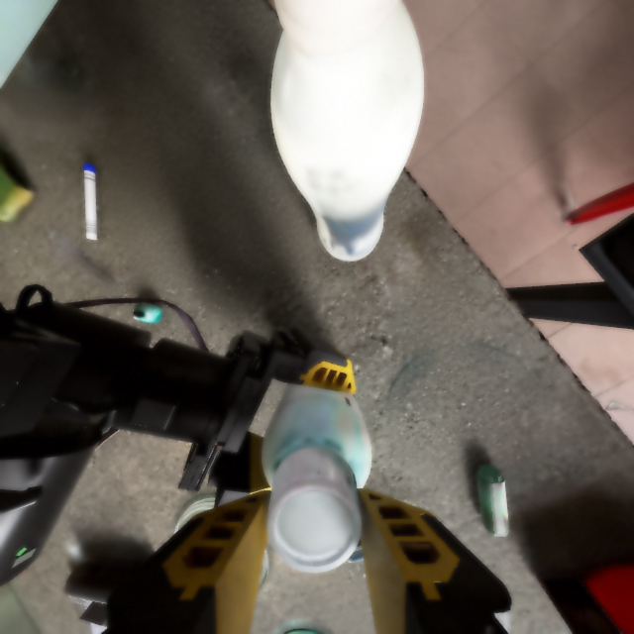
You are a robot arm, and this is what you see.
[request] quick check: the red plastic chair near <595, 207> or pixel <294, 390> closer to cam? Reply in plain English.
[reply] Depth-wise, of the red plastic chair near <595, 207> and pixel <294, 390>, the nearer is pixel <294, 390>.
[request] camera distance: the small green cylinder near <495, 515> less than the white marker pen near <90, 186>? Return a boolean.
[reply] True
[request] Compared to pixel <371, 580>, how much farther from the lens is pixel <87, 303> in centimeters? Reply in plain English.
[reply] From the camera, pixel <87, 303> is more distant than pixel <371, 580> by 5.9 centimeters.
[request] Depth check: which is nearer the camera, pixel <142, 421> or pixel <328, 184>? Reply in plain English.
[reply] Of pixel <142, 421> and pixel <328, 184>, the shallower in depth is pixel <328, 184>.
[request] depth of pixel <573, 578>
Measure in centimeters. Reply in plain English.
[reply] Measured from the camera, pixel <573, 578> is 24.7 centimeters away.
[request] Compute the depth of pixel <97, 622> in camera coordinates. Measure in centimeters. Reply in plain English.
[reply] Pixel <97, 622> sits 31.7 centimeters from the camera.
